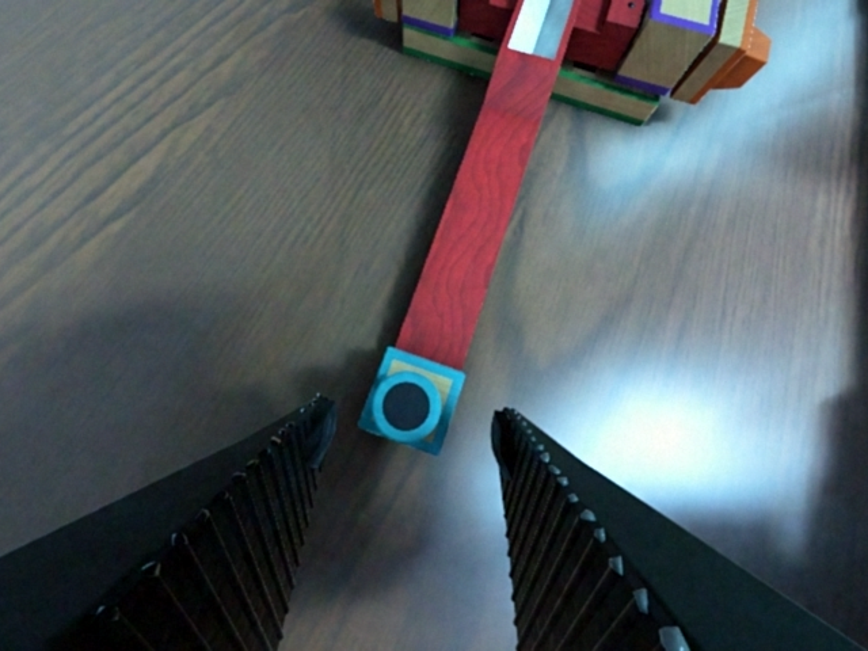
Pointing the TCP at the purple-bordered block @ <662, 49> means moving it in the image up.
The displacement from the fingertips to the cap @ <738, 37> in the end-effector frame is 5.9 inches to the right, 4.6 inches up and 5.1 inches forward.
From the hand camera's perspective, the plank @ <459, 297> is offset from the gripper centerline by 0.5 inches up.
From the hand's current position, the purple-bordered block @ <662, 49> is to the right.
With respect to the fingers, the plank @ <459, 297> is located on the right.
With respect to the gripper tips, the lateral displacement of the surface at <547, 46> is 2.3 inches to the right.
